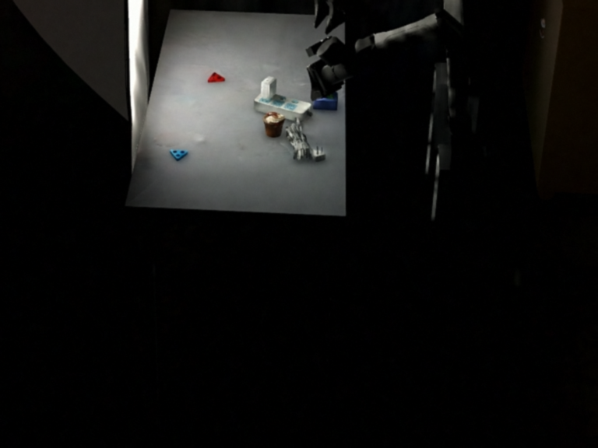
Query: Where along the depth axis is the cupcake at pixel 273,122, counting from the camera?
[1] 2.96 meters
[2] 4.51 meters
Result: 2
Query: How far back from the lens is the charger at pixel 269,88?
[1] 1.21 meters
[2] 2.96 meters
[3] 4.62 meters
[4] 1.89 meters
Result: 3
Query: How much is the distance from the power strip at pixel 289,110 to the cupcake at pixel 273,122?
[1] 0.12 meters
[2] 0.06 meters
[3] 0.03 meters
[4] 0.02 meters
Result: 1
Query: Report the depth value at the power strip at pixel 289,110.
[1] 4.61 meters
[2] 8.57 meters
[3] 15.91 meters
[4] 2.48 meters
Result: 1
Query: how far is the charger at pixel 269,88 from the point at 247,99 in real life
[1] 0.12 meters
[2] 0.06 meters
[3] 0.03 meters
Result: 1
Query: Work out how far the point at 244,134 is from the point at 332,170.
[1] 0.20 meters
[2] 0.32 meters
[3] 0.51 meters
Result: 2
